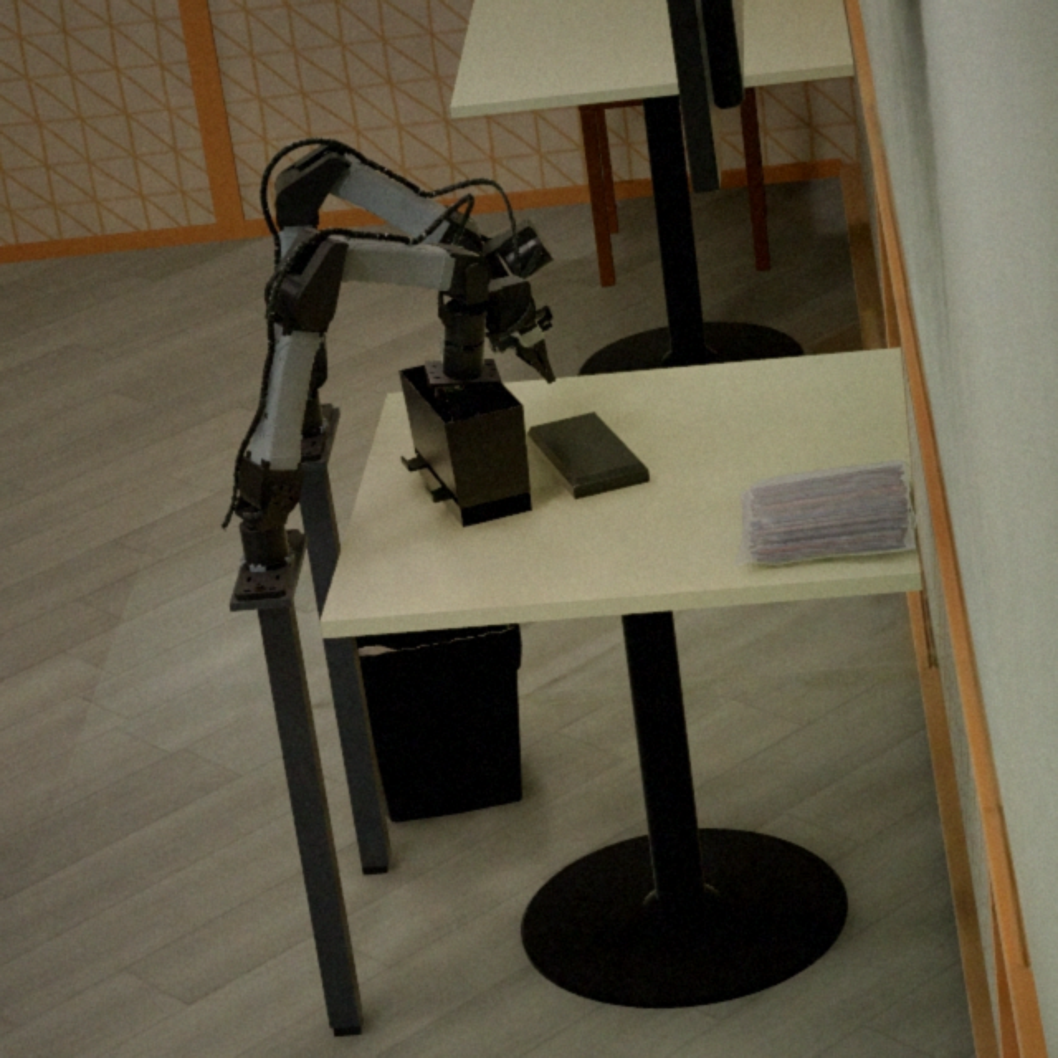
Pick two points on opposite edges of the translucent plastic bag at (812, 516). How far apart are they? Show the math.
Actual size ≈ 22.5 cm
Endpoints: (742, 525), (910, 504)
Size in pixels = √((910 − 742)² + (525 − 504)²) = 169 px
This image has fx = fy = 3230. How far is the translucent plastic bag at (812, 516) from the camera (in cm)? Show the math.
Distance from the camera = focal length × actual size ÷ size in pixels = 3230 × 22.5 ÷ 169 = 430.0 cm
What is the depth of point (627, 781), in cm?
532.9
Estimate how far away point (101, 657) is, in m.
6.01
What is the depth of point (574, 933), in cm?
488.3
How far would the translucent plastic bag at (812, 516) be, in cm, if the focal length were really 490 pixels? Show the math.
Distance from the camera = focal length × actual size ÷ size in pixels = 490 × 22.5 ÷ 169 = 65.2 cm
